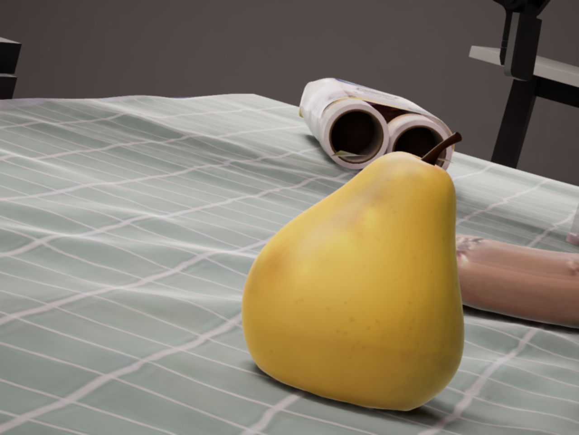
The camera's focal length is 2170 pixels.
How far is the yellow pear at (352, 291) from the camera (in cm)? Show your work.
Actual span: about 7.8 cm
Opposite edges: (351, 179), (354, 404)
Apparent span = sqrt((354 - 351)^2 + (404 - 179)^2) = 225 px
Depth = focal length * actual span / apparent span = 2170 * 7.8 / 225 = 75.2 cm
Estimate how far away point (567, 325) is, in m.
1.05
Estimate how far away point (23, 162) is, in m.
1.11
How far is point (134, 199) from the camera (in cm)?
109.9
